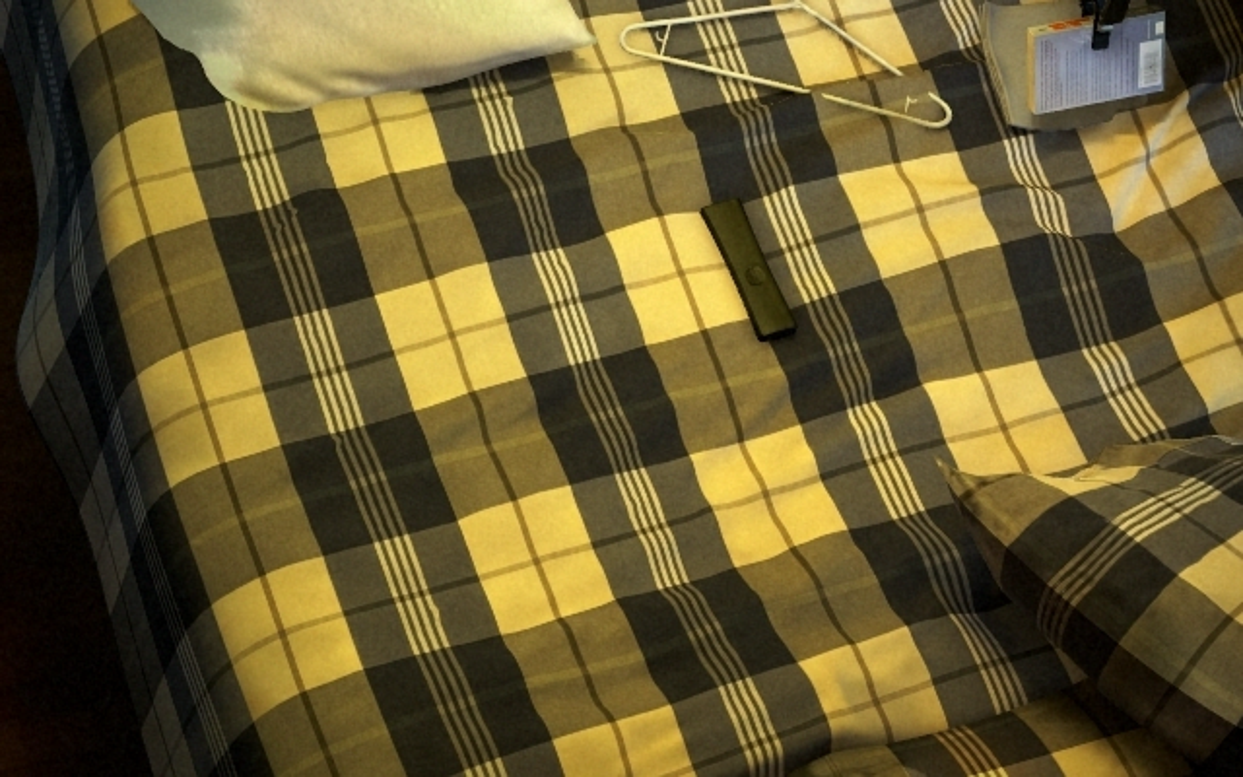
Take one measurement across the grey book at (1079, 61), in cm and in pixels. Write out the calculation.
Physical size ~ 17.6 cm
Edge pixels: (1027, 72), (1165, 45)
Size in the image = sqrt((1165 - 1027)**2 + (72 - 45)**2) = 141 px
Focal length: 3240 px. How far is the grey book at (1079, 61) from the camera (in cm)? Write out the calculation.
Distance from the camera = focal length * physical size / size in the image = 3240 * 17.6 / 141 = 404.4 cm
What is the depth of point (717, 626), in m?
3.611
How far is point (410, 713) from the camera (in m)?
3.501
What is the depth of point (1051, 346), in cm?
390.0
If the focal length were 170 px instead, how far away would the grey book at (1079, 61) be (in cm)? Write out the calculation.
Distance from the camera = focal length * physical size / size in the image = 170 * 17.6 / 141 = 21.2 cm
